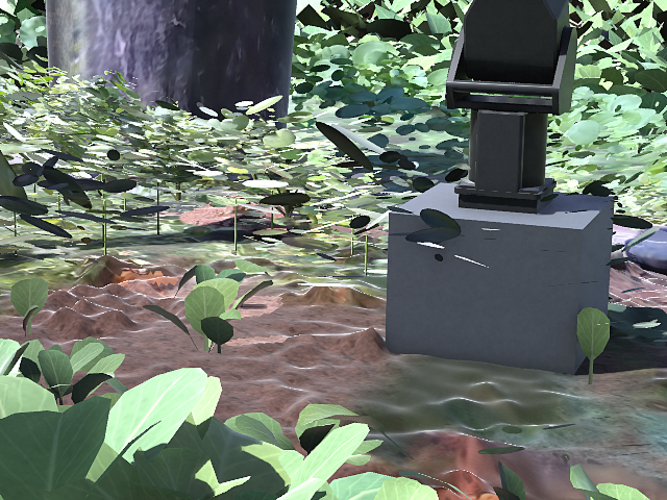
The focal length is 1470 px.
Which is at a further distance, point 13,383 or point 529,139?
point 529,139

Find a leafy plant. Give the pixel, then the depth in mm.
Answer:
[202,154], 1386 mm

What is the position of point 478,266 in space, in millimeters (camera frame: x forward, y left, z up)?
(1045, -103, -11)

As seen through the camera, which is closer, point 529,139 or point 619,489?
point 619,489

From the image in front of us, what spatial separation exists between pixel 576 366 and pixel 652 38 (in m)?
2.381

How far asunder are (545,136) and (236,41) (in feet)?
2.243

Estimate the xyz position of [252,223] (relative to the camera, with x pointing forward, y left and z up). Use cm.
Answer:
(148.4, 8.1, 2.7)

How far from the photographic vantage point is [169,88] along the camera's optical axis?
5.493 ft

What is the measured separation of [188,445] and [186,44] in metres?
1.000

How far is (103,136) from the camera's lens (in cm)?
131.1

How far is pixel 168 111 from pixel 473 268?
21.37 inches

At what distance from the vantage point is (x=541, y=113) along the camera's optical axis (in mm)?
1058

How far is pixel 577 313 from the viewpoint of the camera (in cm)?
102.8

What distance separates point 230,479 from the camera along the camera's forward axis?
0.725 meters

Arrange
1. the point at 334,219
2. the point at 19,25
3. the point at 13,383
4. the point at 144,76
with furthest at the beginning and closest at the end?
the point at 19,25 > the point at 144,76 > the point at 334,219 > the point at 13,383

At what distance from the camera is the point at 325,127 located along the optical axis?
1193 mm

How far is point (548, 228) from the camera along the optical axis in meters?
1.023

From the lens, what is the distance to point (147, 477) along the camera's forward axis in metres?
0.673
